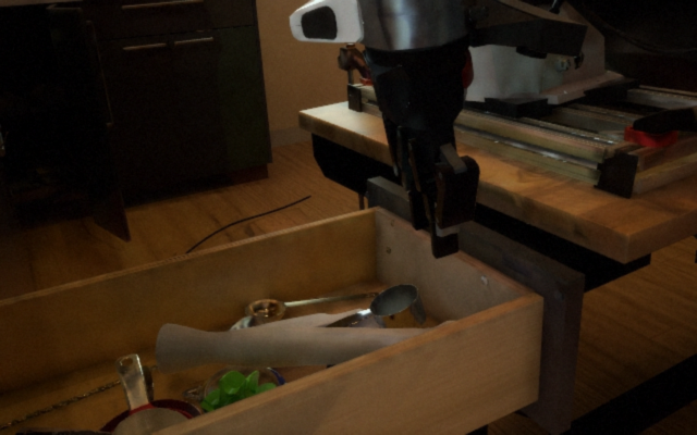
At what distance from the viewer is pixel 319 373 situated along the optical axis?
0.445m

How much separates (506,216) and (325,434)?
296 millimetres

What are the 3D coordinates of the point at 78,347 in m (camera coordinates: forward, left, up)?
(0.610, 0.258, -0.124)

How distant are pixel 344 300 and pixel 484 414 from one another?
0.218 metres

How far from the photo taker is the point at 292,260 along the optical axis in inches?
27.44

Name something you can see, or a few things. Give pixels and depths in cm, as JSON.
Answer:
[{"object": "twisted bar spoon", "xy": [56, 406], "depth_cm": 56.3}, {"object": "metal scoop", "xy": [265, 306], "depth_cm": 69.3}, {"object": "measuring cup", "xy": [135, 380], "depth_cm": 50.9}]

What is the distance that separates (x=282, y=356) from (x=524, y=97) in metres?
0.405

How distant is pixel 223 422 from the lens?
407 millimetres

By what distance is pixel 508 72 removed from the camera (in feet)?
2.380

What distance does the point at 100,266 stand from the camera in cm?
227.1

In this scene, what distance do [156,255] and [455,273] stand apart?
190.8cm

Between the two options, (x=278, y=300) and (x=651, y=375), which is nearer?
(x=278, y=300)

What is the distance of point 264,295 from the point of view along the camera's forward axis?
0.693 metres

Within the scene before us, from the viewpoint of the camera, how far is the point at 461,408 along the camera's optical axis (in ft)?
1.690

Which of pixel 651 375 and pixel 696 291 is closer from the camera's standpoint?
pixel 651 375

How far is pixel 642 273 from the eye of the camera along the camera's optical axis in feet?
6.554

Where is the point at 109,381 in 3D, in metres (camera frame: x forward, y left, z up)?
(0.599, 0.224, -0.154)

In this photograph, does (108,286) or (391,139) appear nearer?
(391,139)
